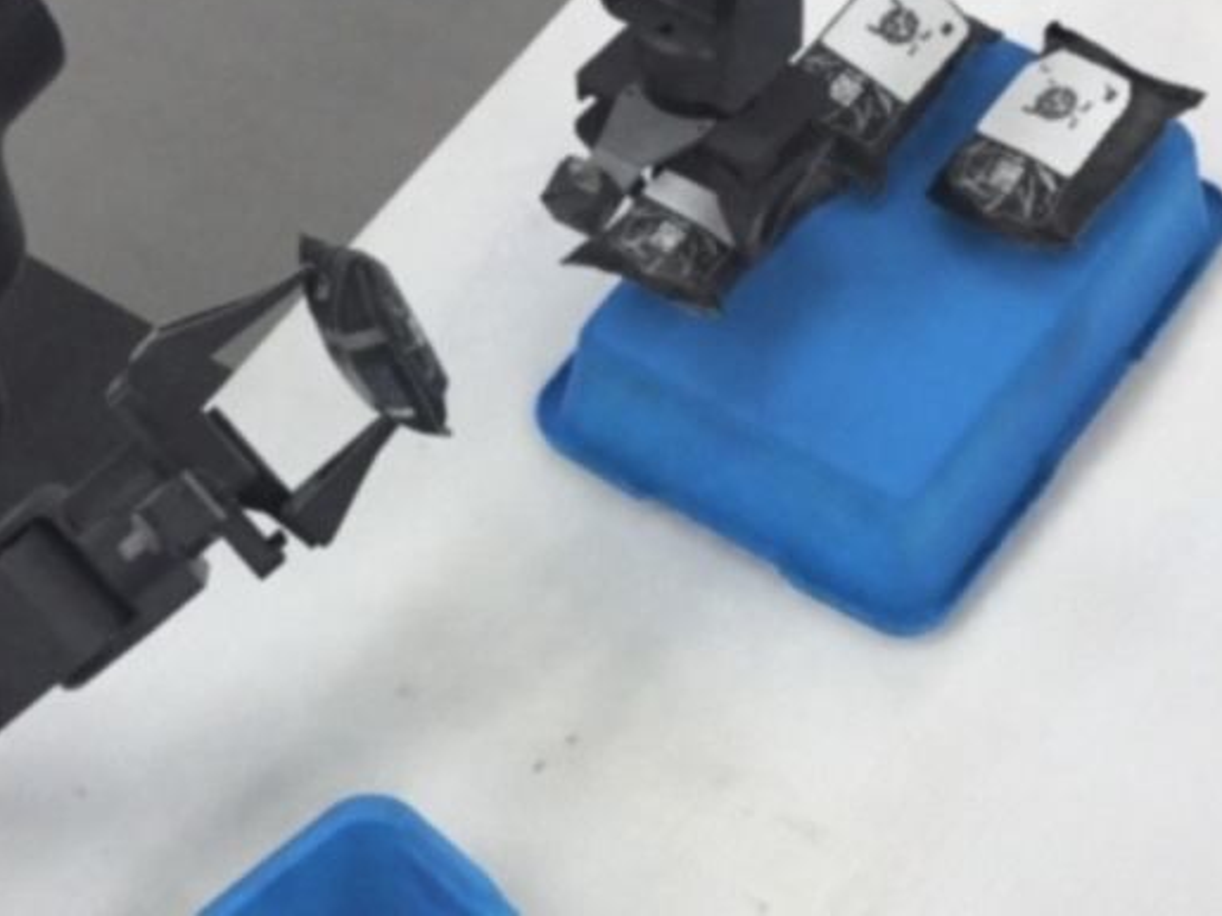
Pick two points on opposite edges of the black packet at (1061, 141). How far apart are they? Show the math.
Physical size ~ 7.3 cm
Edges: (1001, 96), (1121, 187)
Apparent size = sqrt((1121 - 1001)**2 + (187 - 96)**2) = 151 px
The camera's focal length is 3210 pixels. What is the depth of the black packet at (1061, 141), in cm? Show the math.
Distance from the camera = focal length * physical size / apparent size = 3210 * 7.3 / 151 = 155.2 cm
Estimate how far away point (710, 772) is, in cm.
149.8
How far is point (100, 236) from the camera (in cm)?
266.4
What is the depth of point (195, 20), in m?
2.790
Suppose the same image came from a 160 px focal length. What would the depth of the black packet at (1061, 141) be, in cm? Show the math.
Distance from the camera = focal length * physical size / apparent size = 160 * 7.3 / 151 = 7.7 cm
